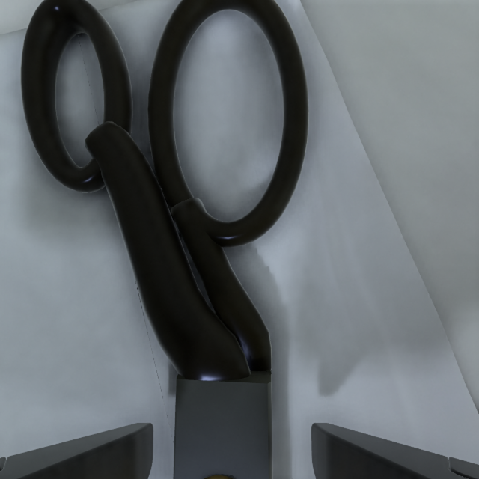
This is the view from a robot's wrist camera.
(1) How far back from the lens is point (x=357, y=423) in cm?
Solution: 8.7 cm
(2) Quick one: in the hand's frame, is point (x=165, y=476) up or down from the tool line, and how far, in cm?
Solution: Down: 1.7 cm
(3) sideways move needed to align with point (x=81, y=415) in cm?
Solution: Left: 4.5 cm
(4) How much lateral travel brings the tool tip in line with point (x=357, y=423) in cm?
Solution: Right: 3.7 cm
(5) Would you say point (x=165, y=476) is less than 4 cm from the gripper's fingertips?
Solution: Yes
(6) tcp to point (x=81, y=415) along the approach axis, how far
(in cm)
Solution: 1.2 cm
